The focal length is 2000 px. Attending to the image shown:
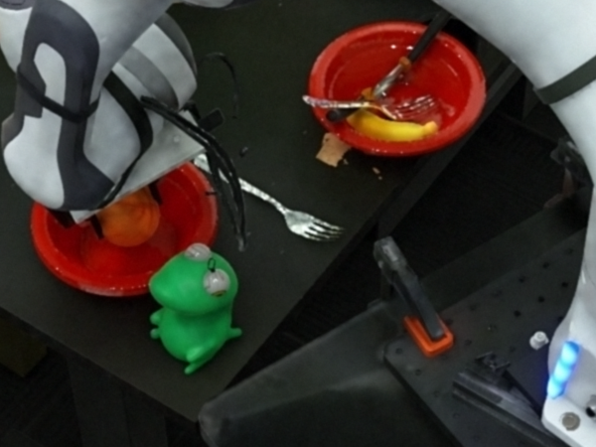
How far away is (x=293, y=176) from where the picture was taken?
198.9 centimetres

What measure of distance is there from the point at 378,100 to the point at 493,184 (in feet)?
2.968

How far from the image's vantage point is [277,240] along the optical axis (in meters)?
1.940

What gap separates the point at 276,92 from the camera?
205.7 cm

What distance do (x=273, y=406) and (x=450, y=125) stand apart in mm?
463

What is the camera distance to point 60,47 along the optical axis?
143.2cm

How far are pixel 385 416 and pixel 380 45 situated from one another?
56.2cm

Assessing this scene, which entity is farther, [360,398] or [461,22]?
[461,22]

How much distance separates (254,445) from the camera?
1.581 metres

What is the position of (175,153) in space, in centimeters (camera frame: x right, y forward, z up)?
(-10.6, 171.6, 6.0)

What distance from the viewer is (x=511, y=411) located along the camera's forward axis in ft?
5.092

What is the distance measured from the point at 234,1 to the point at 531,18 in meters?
0.184

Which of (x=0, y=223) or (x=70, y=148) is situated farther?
(x=0, y=223)

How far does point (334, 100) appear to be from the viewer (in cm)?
201.0

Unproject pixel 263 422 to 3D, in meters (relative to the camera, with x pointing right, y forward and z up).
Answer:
(-0.027, 1.594, -0.159)

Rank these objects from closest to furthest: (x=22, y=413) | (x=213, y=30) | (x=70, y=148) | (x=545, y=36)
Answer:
(x=545, y=36), (x=70, y=148), (x=213, y=30), (x=22, y=413)

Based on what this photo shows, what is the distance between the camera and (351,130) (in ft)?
6.421
